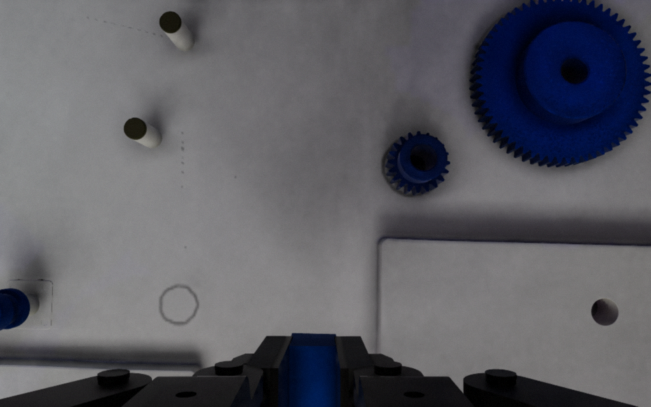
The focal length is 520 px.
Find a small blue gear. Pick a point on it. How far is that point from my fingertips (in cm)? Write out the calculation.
Where the fingertips would meet: pixel (313, 383), depth ~ 12.7 cm
Small blue gear: pixel (412, 176), depth ~ 17.4 cm
Forward = object depth - fingertip depth = 17.4 - 12.7 = 4.7 cm
Right of the fingertips ~ 3.2 cm
Down from the fingertips ~ -5.3 cm
Total distance = sqrt(forward**2 + right**2 + down**2) = sqrt(4.7**2 + 3.2**2 + (-5.3)**2) = 7.8 cm
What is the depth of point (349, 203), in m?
0.19
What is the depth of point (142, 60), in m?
0.20
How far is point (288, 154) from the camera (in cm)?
19.5
